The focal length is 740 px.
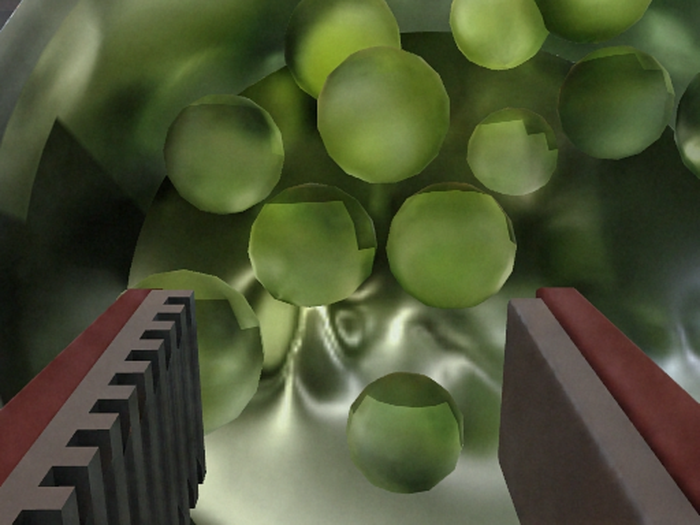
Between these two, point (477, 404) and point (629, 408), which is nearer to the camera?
point (629, 408)

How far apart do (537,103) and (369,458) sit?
0.083 meters

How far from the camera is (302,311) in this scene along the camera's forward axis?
0.140 m

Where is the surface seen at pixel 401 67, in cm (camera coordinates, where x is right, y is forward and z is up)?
(0.9, 13.6, 3.6)

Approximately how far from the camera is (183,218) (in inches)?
6.11

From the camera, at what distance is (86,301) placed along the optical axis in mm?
134

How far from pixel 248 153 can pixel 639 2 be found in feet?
0.258

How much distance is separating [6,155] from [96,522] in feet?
0.289

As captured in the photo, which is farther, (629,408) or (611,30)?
(611,30)

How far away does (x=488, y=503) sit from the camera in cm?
12.6

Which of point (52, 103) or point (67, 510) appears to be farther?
point (52, 103)

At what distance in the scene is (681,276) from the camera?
0.140 metres

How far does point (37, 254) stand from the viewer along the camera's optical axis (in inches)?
4.70

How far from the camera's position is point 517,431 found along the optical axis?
0.220 feet

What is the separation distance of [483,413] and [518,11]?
76 millimetres

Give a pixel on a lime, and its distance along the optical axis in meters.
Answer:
(417, 449), 0.122 meters

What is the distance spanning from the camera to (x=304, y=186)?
14.1 centimetres

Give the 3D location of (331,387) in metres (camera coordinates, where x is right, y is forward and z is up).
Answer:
(-0.003, 0.135, -0.023)
